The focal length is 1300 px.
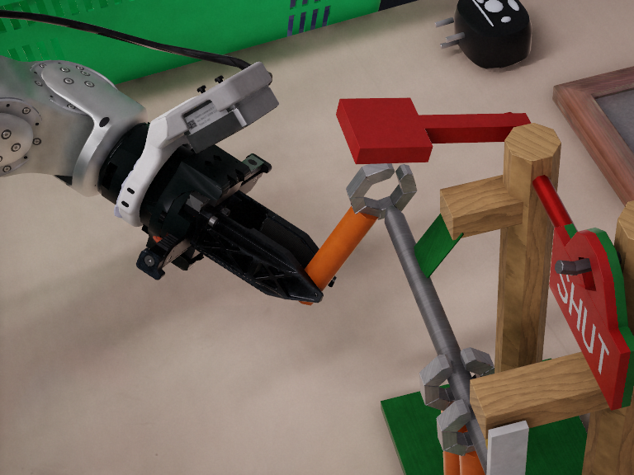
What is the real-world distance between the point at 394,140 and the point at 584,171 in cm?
33.1

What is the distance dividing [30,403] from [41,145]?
0.168 metres

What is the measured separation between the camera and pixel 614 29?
99.3cm

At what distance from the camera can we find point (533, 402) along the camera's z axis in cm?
52.7

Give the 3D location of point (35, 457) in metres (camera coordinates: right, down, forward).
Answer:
(-0.166, 0.130, 0.768)

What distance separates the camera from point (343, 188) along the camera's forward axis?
0.899 metres

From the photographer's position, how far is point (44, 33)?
0.928m

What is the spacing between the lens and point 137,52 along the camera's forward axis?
0.976 meters

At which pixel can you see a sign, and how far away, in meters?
(594, 300), 0.488 meters

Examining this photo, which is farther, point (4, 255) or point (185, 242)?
point (4, 255)

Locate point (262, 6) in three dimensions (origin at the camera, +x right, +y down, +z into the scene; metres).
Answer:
(-0.041, -0.175, 0.982)

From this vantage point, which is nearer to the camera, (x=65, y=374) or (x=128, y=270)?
(x=65, y=374)

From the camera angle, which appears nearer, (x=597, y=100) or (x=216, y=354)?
(x=216, y=354)

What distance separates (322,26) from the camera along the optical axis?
1.050 metres

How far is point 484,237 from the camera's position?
85.9cm

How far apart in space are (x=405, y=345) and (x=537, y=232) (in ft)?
0.637

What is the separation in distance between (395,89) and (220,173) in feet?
0.930

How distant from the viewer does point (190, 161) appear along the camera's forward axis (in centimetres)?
71.4
